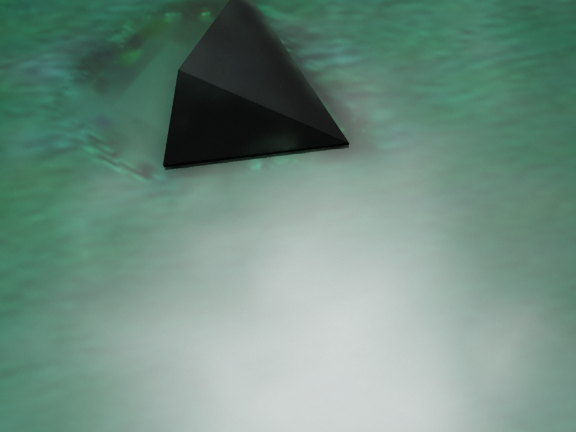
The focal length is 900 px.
The camera sees the spot at [354, 216] at a depth of 9.8 inches.
The depth of the spot at [383, 129] is 10.4 inches.
Seen from the camera, the spot at [483, 25] lies at a depth of 11.0 inches.
The segment joining the spot at [148, 69] and the spot at [29, 242] has a length of 2.6 inches.
In the comparison between the spot at [540, 234] and the spot at [148, 69], the closer to the camera is the spot at [540, 234].
The range from the camera to the spot at [29, 242] is 10.1 inches.
The camera is separated from the spot at [413, 248] by 9.6 inches.
